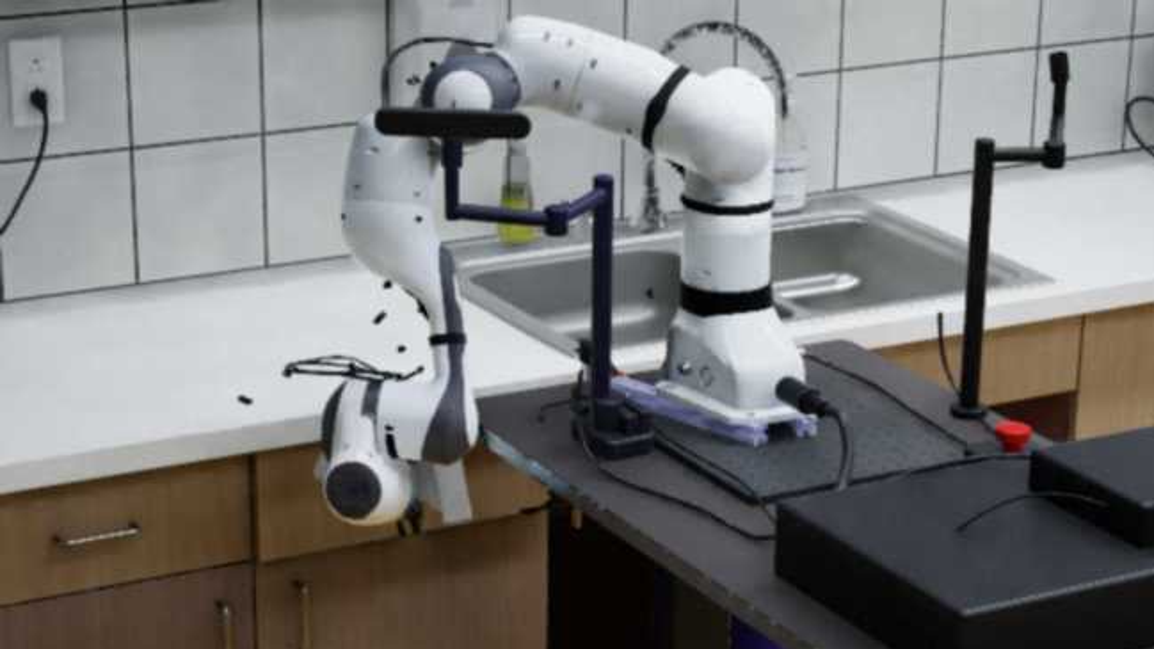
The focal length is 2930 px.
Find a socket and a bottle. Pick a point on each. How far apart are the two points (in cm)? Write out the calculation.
Socket: at (16, 70), depth ≈ 404.1 cm
Bottle: at (516, 184), depth ≈ 445.4 cm
Gap across the image ≈ 67.4 cm
Depth gap = 445.4 − 404.1 = 41.3 cm
Total distance = √(gap across the image² + depth gap²) = √(67.4² + 41.3²) = 79.0 cm
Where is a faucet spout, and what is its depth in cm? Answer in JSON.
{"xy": [706, 29], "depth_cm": 444.5}
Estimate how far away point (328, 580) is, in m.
3.874
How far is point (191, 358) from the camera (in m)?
3.941
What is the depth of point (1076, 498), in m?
3.092
